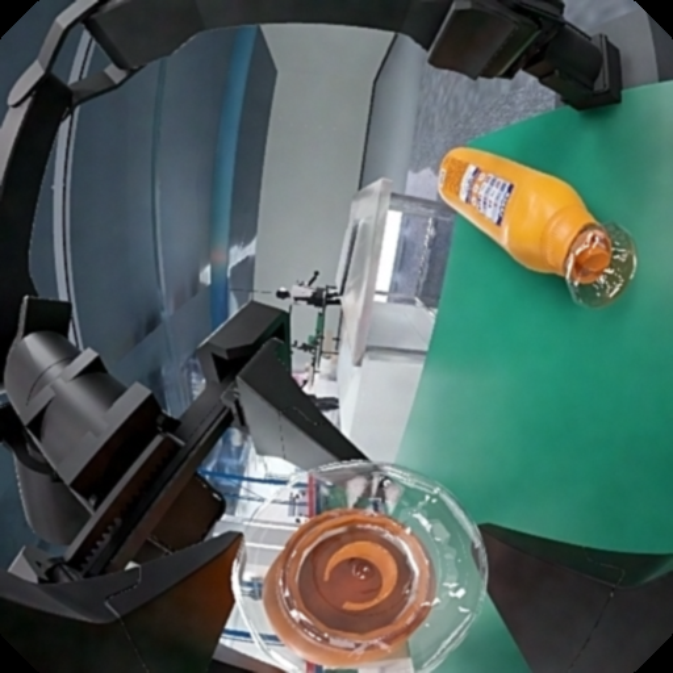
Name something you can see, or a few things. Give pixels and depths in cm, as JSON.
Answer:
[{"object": "orange bottle", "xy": [544, 222], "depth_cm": 17.8}]

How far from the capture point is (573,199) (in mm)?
168

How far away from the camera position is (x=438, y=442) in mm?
459

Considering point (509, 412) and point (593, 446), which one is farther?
point (509, 412)

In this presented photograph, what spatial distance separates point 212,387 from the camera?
13.3cm

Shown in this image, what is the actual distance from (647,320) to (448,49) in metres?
0.225

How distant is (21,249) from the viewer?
0.121 meters

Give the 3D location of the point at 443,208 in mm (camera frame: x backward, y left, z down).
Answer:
(-1104, -424, -508)

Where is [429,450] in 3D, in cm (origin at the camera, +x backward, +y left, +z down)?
(-48.9, -15.8, 19.4)

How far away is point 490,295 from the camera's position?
356 mm

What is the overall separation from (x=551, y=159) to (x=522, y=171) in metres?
0.070

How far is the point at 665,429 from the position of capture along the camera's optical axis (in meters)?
0.107

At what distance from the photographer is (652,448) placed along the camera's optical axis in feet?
0.376

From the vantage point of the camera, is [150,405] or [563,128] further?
[563,128]

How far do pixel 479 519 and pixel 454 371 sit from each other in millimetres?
220

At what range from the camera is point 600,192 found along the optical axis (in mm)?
171

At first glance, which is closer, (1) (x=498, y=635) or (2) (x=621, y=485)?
(2) (x=621, y=485)
